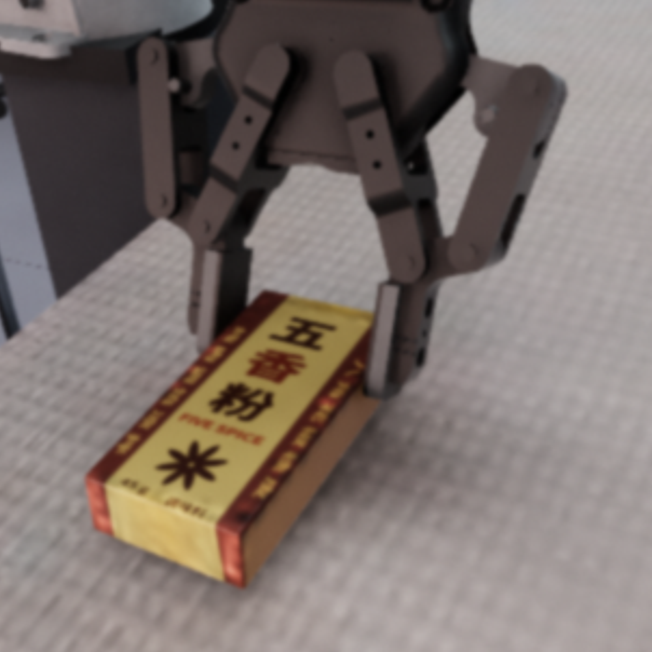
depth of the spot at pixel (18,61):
26 in
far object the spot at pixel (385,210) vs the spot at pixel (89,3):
the spot at pixel (89,3)
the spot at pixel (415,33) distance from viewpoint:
11 in
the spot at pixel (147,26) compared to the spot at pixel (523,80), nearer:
the spot at pixel (523,80)
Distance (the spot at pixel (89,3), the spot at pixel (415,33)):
17 in
